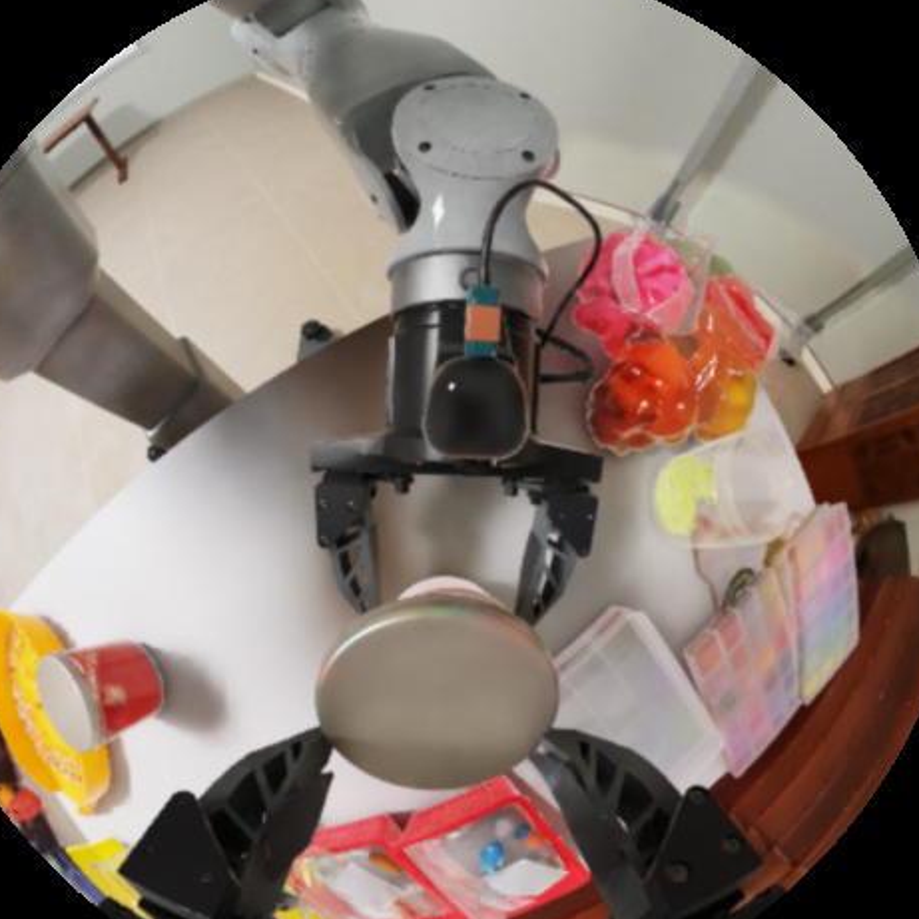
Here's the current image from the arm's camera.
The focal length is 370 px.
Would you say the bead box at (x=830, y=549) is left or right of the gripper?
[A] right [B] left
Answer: A
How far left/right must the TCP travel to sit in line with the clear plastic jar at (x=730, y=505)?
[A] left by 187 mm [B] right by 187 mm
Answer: B
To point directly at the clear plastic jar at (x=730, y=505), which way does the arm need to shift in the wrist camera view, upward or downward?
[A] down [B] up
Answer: B
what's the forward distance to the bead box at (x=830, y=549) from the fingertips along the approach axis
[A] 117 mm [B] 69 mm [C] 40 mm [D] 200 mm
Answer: A
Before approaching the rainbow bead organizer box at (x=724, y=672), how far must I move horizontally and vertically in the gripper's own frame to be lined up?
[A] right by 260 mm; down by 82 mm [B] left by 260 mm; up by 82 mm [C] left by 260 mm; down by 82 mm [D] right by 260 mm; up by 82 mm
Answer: A
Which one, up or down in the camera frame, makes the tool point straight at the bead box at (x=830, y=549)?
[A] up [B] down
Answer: A
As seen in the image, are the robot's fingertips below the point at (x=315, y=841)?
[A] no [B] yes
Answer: A
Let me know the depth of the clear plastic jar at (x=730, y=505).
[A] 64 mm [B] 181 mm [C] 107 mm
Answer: B
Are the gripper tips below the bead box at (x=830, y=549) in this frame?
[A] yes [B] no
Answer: A
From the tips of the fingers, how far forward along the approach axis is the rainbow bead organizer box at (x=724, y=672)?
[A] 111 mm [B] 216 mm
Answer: A
